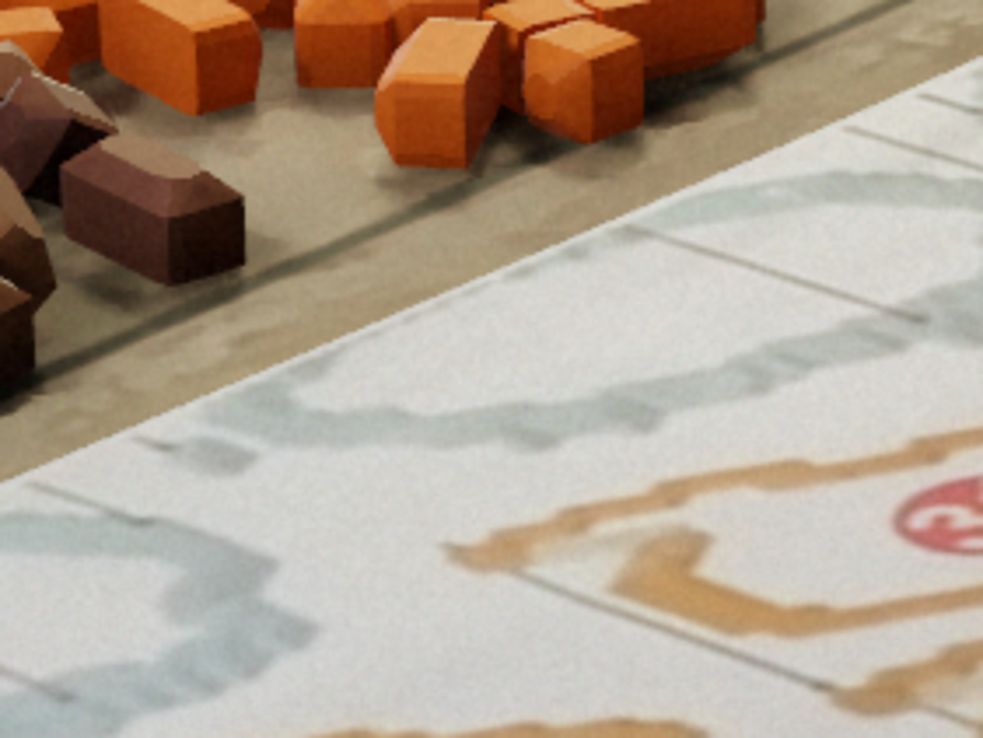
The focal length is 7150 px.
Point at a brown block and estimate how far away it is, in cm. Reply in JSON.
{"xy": [187, 232], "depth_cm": 52.7}
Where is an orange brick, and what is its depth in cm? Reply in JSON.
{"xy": [439, 110], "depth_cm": 54.6}
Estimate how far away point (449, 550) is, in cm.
47.9
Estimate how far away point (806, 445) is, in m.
0.49
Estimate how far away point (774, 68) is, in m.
0.57
